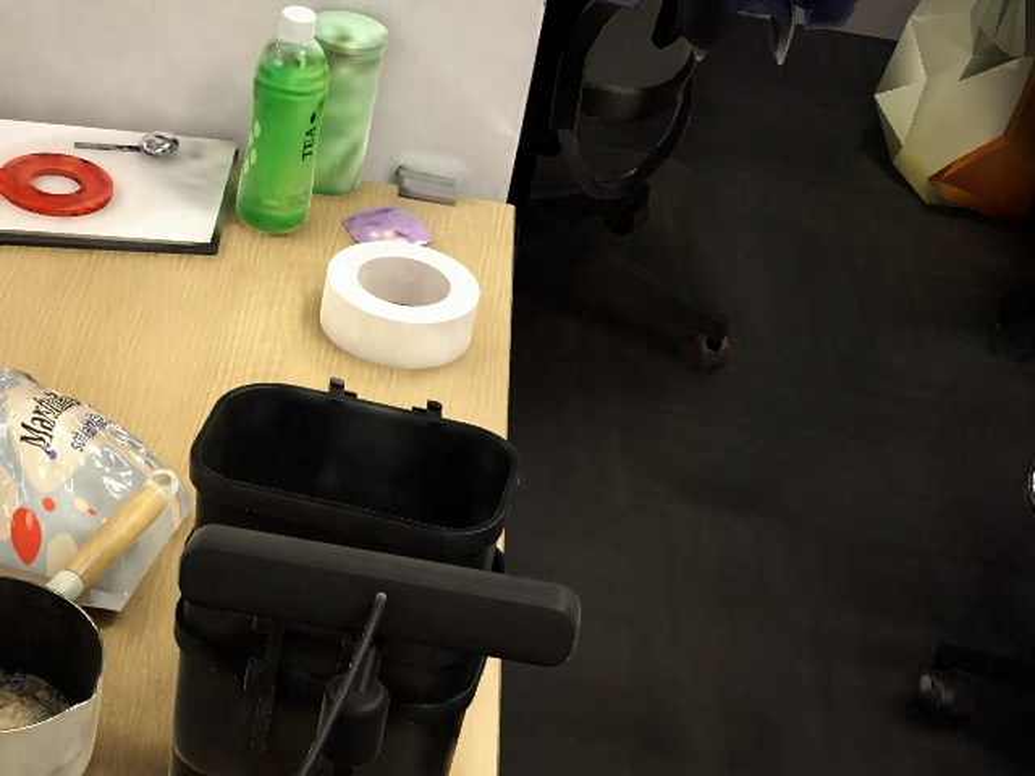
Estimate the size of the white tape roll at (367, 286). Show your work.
Actual size ≈ 13.2 cm
Endpoints: (323, 292), (475, 317)
Apparent size = √((475 − 323)² + (317 − 292)²) = 154 px
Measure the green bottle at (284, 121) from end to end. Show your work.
Actual size ≈ 21.1 cm
Endpoints: (270, 232), (300, 6)
Apparent size = √((300 − 270)² + (232 − 6)²) = 228 px
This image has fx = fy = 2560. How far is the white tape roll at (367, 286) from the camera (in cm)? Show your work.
Depth = focal length × actual size ÷ apparent size = 2560 × 13.2 ÷ 154 = 219.4 cm
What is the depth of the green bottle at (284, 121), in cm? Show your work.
Depth = focal length × actual size ÷ apparent size = 2560 × 21.1 ÷ 228 = 236.9 cm
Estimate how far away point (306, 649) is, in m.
1.549
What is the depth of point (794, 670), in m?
3.178
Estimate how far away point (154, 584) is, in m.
1.872
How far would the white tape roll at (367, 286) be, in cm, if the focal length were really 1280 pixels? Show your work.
Depth = focal length × actual size ÷ apparent size = 1280 × 13.2 ÷ 154 = 109.7 cm
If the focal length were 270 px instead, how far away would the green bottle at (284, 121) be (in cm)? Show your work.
Depth = focal length × actual size ÷ apparent size = 270 × 21.1 ÷ 228 = 25.0 cm
